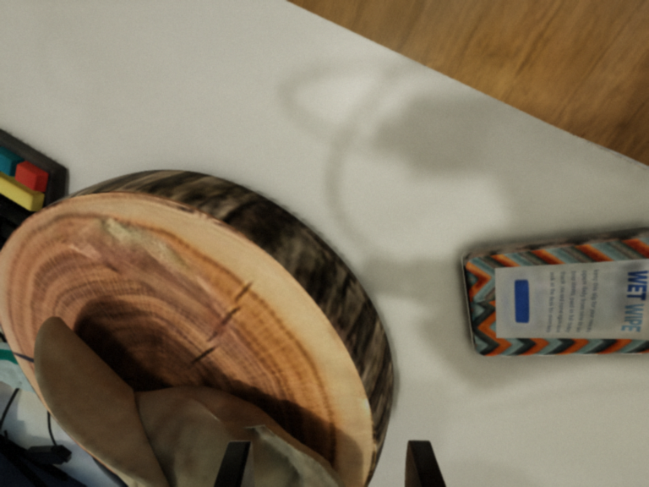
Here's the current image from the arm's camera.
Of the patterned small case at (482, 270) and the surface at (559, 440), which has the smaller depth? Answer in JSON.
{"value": "patterned small case at (482, 270)"}
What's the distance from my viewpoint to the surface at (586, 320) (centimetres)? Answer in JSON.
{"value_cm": 20}
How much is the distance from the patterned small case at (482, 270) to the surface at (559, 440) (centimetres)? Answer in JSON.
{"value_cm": 17}
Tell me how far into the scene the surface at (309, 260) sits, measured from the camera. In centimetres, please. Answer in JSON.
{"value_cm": 20}
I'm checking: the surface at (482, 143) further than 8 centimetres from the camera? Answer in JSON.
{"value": true}
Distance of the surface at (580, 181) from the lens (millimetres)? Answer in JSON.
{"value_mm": 181}
